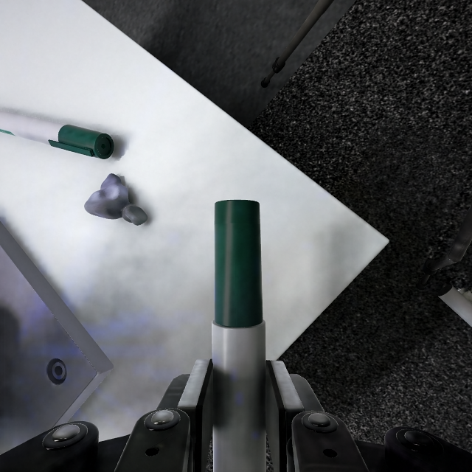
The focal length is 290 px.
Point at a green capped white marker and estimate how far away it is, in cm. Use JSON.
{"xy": [228, 354], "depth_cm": 9.6}
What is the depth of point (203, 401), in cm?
7.6
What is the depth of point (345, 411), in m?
0.814
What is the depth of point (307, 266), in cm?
17.1
